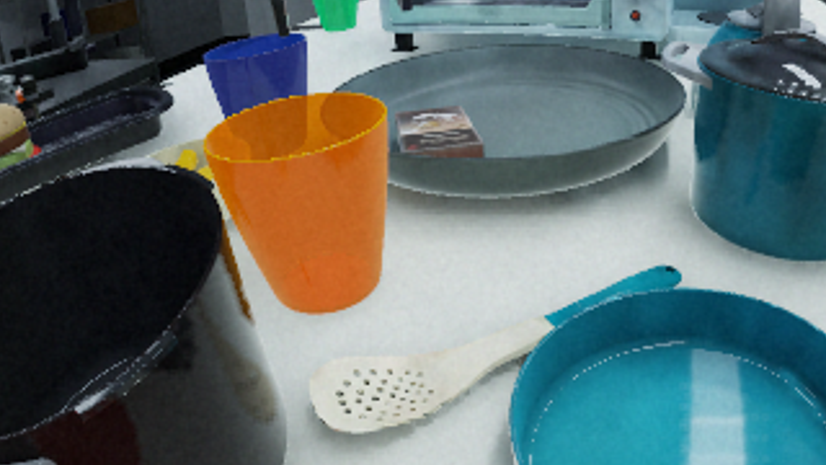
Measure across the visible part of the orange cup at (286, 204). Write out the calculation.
True size ≈ 6.5 cm
Edges: (224, 204), (386, 204)
Size in pixels = 386 − 224 = 162 px
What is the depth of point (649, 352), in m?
0.204
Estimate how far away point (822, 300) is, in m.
0.220
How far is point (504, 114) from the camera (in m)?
0.435
